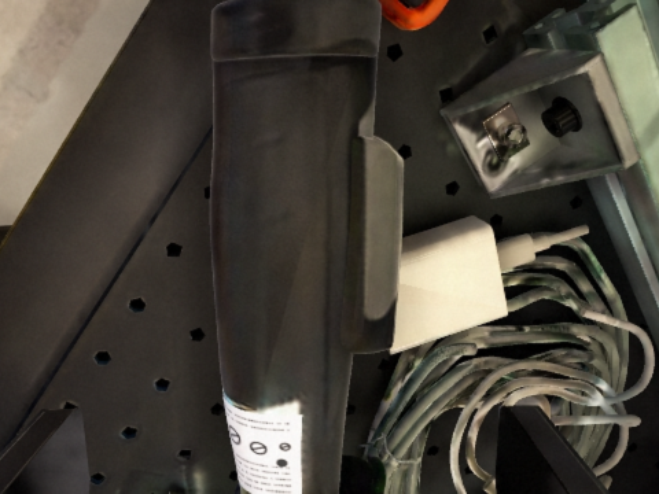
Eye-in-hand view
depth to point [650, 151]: 19 cm.
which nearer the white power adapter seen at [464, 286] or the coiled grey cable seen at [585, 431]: The white power adapter.
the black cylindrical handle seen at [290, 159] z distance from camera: 16 cm.
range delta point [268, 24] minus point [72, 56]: -67 cm.
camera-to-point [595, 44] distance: 17 cm.
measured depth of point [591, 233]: 24 cm.
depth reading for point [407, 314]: 21 cm.
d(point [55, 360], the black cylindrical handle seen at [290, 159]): 14 cm.
